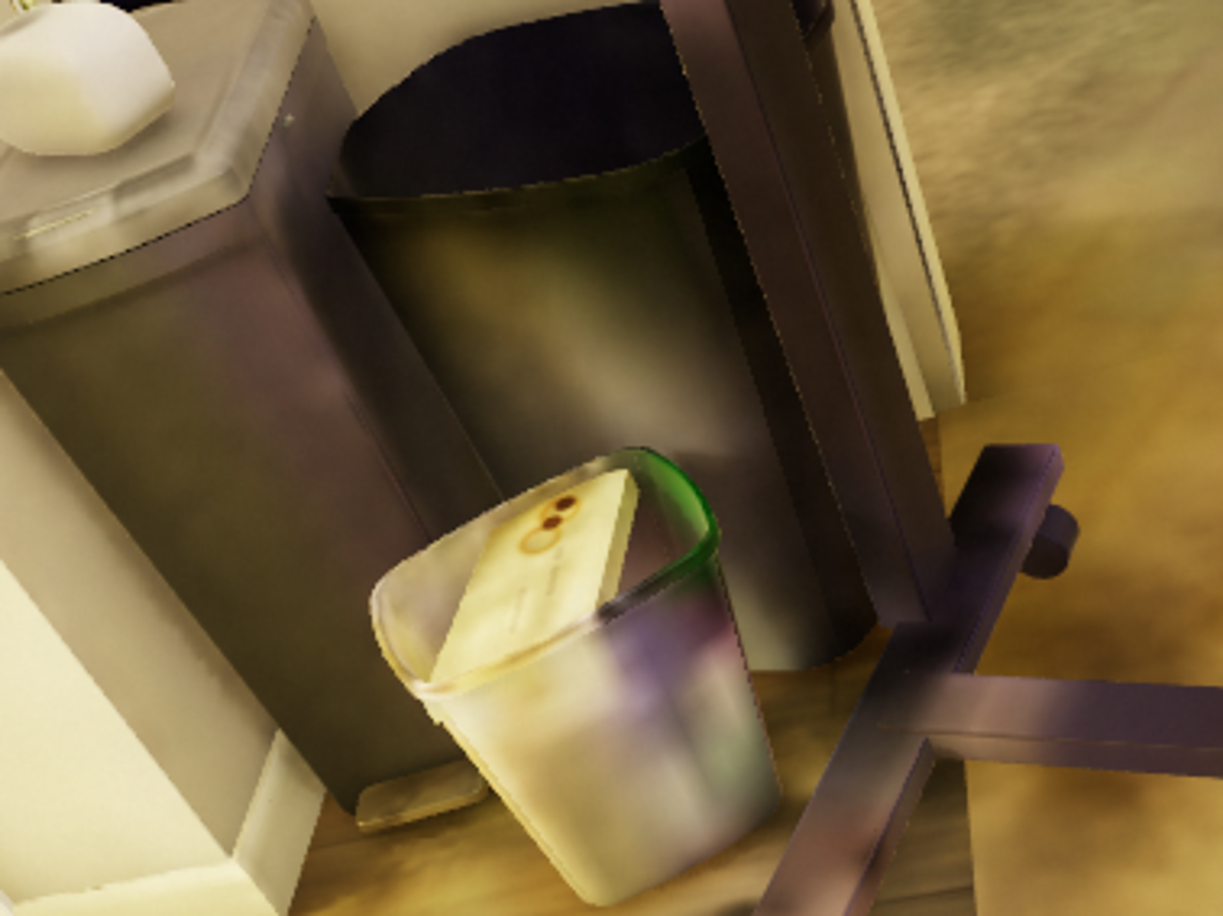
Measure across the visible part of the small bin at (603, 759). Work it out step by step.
Actual size ≈ 32.9 cm
Opposite edges: (504, 504), (707, 860)
Apparent size = √((707 - 504)² + (860 - 504)²) = 410 px
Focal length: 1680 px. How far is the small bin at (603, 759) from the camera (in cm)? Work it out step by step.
Distance = focal length · actual size / apparent size = 1680 · 32.9 / 410 = 134.8 cm
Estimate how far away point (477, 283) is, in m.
1.288
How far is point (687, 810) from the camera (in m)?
1.333
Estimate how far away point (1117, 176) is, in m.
1.983
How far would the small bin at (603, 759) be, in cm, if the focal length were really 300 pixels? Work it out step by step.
Distance = focal length · actual size / apparent size = 300 · 32.9 / 410 = 24.1 cm
